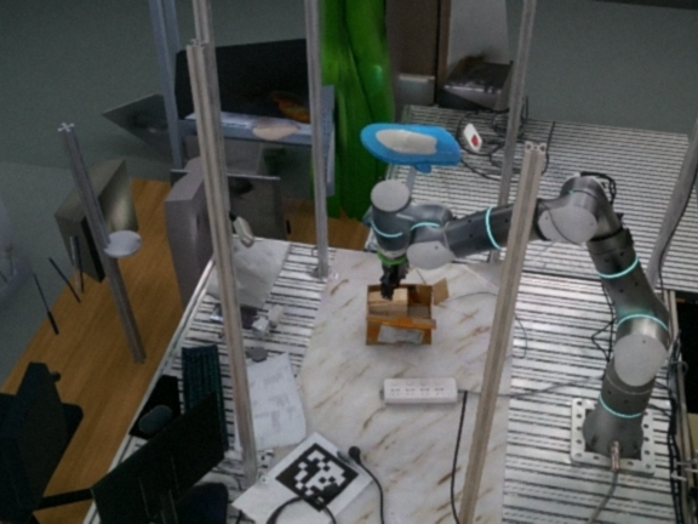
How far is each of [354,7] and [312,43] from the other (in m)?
1.38

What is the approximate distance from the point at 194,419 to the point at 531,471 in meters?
0.91

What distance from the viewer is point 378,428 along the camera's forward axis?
2.49 meters

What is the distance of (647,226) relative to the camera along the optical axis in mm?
3217

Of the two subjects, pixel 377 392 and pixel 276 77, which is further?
pixel 276 77

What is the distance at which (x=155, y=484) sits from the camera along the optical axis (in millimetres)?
2093

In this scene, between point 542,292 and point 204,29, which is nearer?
point 204,29

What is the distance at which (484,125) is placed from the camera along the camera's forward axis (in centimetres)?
369.4

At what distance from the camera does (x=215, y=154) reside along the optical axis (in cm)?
166.3

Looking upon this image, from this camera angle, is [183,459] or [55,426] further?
[55,426]

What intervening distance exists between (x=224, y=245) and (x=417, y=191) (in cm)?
165.2

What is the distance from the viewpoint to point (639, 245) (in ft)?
10.29

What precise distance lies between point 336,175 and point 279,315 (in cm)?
150.8

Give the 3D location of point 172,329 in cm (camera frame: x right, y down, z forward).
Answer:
(-73.8, 28.2, 380.8)

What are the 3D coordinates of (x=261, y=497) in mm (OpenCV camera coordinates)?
(-225, 603, 2324)

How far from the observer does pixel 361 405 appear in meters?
2.55

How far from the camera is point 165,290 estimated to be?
13.068ft
